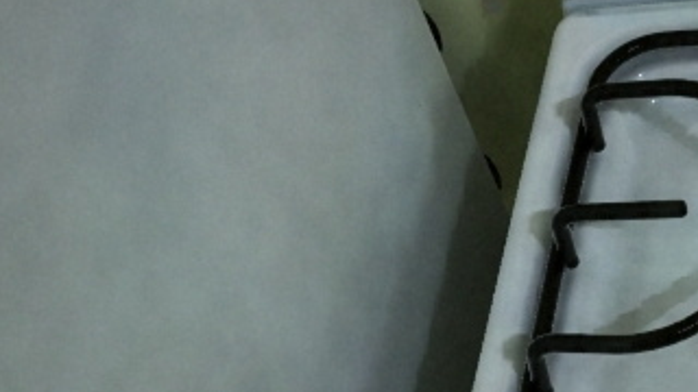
If I'm looking through this camera, how far away is the point at (269, 260) in millimeters? Answer: The depth at the point at (269, 260) is 606 mm.
In terms of depth, which comes first from the camera: the point at (480, 216) or the point at (31, 155)? Answer: In the depth comparison of the point at (480, 216) and the point at (31, 155), the closer one is the point at (31, 155).
I want to know how far the point at (323, 227) is from the camera. (Unit: millimeters) Answer: Measured from the camera, the point at (323, 227) is 649 mm away.
Find the distance between the point at (188, 140) and the camera. (Unit: millimeters) Answer: The z-distance from the camera to the point at (188, 140) is 560 mm.
Would you say the point at (393, 351) sits under 500 mm away from the camera? Answer: No.
